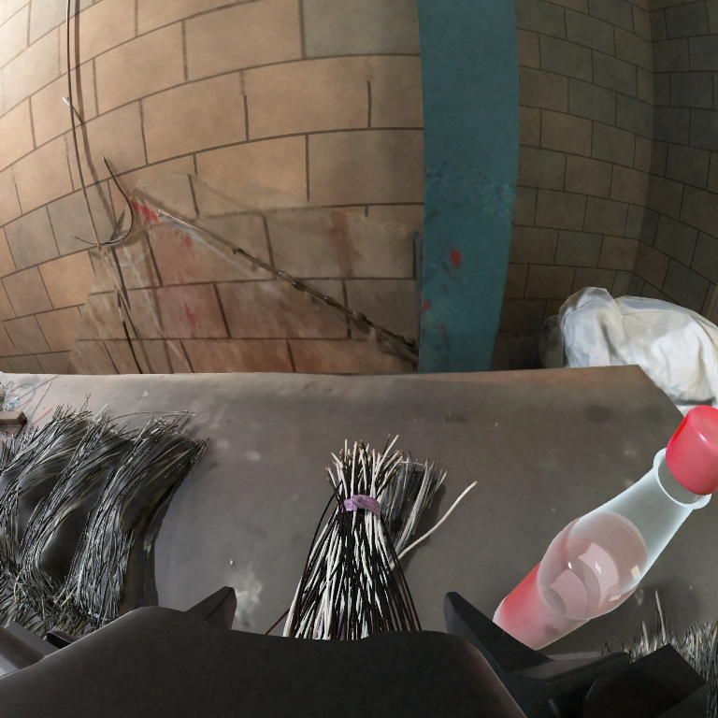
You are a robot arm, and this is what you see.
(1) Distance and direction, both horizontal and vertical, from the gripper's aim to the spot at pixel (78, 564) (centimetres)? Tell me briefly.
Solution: Move the gripper 24.0cm to the left and 8.8cm down.
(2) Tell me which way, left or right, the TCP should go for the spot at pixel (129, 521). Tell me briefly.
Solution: Confirmed: left.
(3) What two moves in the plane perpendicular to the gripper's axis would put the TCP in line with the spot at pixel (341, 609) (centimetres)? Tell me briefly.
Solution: Shift 0.3cm to the left and 7.5cm down.
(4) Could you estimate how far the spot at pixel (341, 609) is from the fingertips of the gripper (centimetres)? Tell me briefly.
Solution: It's 10.5cm.
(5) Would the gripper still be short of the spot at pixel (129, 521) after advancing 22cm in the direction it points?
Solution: Nope.
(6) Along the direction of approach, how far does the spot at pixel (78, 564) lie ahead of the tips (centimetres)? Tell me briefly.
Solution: About 7.9cm, forward only.
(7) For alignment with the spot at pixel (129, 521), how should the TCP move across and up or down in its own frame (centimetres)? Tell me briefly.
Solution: Shift 20.8cm to the left and 6.3cm down.
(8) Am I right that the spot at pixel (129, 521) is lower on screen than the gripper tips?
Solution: Nope.
